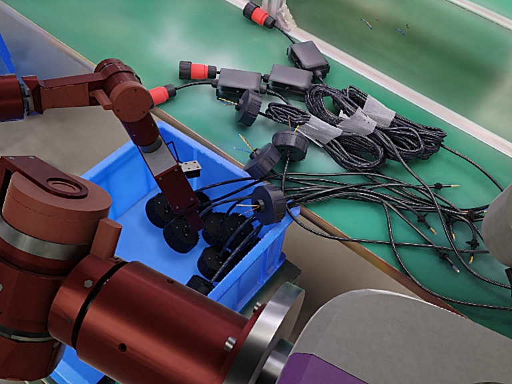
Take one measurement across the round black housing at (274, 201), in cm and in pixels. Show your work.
Physical size ≈ 6.6 cm
Endpoints: (260, 185), (285, 214)
Apparent size = √((285 - 260)² + (214 - 185)²) = 38 px
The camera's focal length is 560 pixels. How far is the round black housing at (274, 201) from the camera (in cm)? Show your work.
Depth = focal length × physical size / apparent size = 560 × 6.6 / 38 = 97.3 cm
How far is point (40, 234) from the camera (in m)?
0.44
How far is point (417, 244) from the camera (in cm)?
97.7
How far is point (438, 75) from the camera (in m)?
1.30
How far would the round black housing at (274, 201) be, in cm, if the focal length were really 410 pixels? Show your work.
Depth = focal length × physical size / apparent size = 410 × 6.6 / 38 = 71.2 cm
